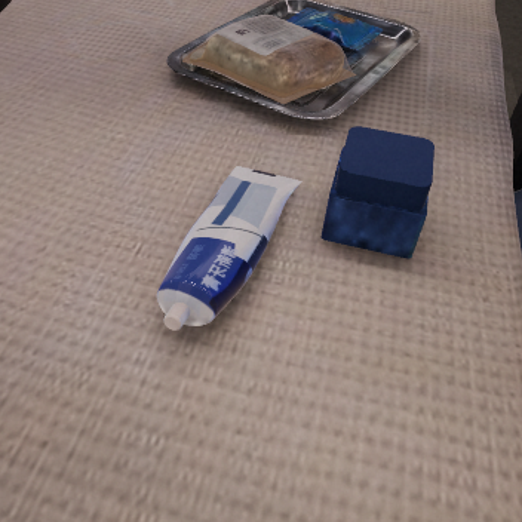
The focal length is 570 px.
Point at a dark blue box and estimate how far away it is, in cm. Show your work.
Pixel: (369, 189)
Endpoints: (367, 250), (394, 132)
Apparent span = √((394 - 367)² + (250 - 132)²) = 121 px
Actual span ≈ 8.3 cm
Distance = focal length × actual span / apparent span = 570 × 8.3 / 121 = 39.1 cm
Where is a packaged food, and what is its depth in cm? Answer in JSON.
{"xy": [264, 48], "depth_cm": 52.2}
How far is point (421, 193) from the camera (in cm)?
35.4
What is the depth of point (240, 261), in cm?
34.3
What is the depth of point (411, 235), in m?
0.373
